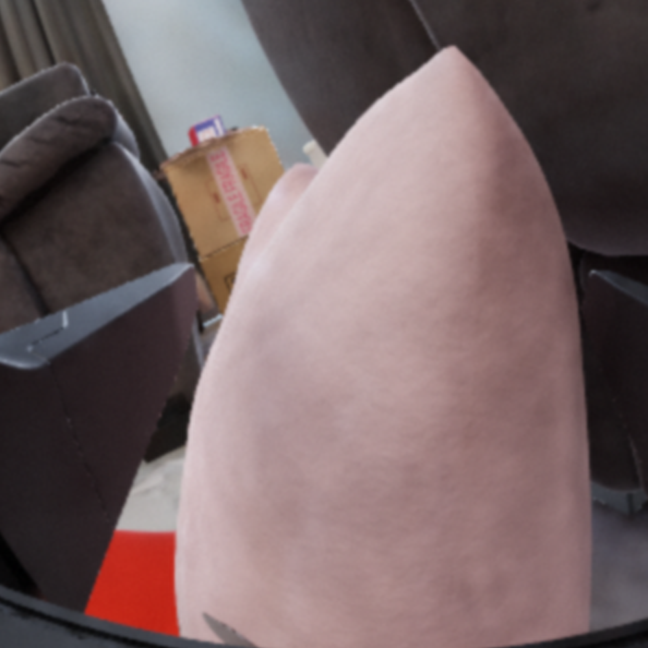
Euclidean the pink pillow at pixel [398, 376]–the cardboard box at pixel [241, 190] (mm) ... 955
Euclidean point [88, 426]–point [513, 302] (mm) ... 65
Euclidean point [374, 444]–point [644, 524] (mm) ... 313
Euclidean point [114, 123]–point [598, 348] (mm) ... 786
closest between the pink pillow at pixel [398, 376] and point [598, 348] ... pink pillow at pixel [398, 376]
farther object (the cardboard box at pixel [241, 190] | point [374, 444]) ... cardboard box at pixel [241, 190]
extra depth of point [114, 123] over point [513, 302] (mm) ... 642
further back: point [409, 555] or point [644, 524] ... point [644, 524]
